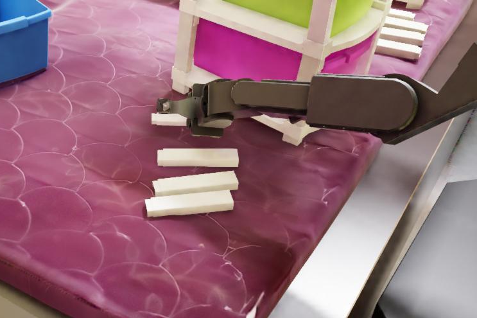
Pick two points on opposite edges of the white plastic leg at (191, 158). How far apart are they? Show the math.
Real span ≈ 16.1 cm
Edges: (158, 158), (238, 158)
Span in pixels = 238 - 158 = 80 px
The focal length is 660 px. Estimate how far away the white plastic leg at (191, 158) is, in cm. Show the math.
Depth = focal length · real span / span in pixels = 660 · 16.1 / 80 = 132.8 cm
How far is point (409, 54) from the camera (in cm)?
162.3
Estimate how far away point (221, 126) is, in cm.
126.2
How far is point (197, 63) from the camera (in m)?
1.487
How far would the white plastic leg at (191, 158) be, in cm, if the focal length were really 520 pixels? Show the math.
Depth = focal length · real span / span in pixels = 520 · 16.1 / 80 = 104.7 cm
